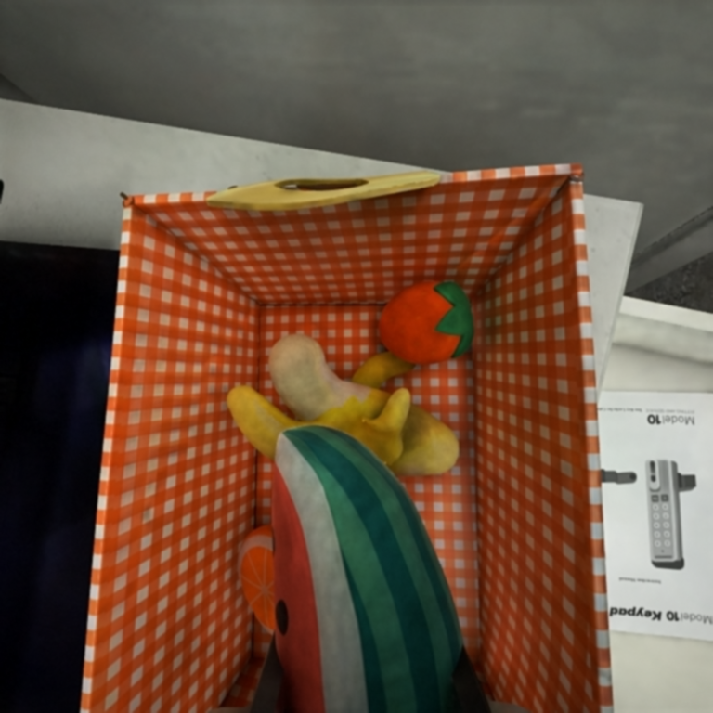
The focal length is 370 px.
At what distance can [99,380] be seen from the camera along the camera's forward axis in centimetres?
23.9

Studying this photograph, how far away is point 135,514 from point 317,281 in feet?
0.457

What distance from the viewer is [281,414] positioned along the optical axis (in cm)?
18.3

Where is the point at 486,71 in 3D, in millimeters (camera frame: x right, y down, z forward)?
(85, -187, 243)

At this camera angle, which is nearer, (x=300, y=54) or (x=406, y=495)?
(x=406, y=495)

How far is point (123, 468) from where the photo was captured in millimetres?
147

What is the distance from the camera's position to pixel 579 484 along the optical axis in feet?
0.399

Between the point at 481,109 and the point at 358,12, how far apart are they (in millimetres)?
107

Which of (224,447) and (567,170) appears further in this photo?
(224,447)

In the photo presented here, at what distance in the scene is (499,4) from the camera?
20.1cm

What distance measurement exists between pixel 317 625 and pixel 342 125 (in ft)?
1.197

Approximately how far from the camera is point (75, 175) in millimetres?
277

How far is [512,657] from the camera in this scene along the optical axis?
0.551 feet

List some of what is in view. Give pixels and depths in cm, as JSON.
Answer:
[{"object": "watermelon plush toy", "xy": [349, 528], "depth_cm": 9.7}, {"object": "red plush toy", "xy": [445, 316], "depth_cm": 17.8}]

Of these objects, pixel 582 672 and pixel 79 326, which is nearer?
pixel 582 672

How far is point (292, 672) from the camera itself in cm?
9.3

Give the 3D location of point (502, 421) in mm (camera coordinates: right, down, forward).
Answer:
(71, 32, 179)

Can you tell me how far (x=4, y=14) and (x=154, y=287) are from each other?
0.349 m
